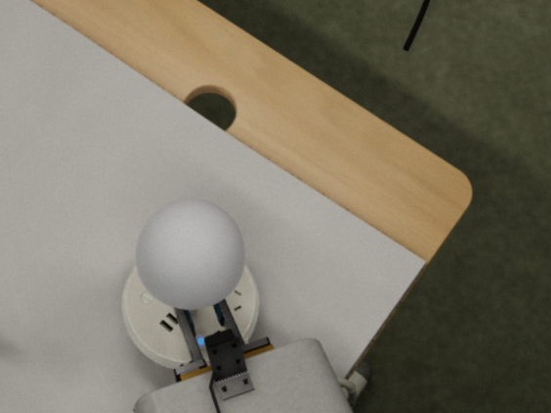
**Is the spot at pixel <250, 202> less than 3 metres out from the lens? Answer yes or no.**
Yes.

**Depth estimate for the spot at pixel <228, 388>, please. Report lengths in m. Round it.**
Approximately 1.4 metres.

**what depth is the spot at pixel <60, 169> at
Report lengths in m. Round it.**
Approximately 1.6 metres.

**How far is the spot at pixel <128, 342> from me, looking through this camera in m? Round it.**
Approximately 1.6 metres.

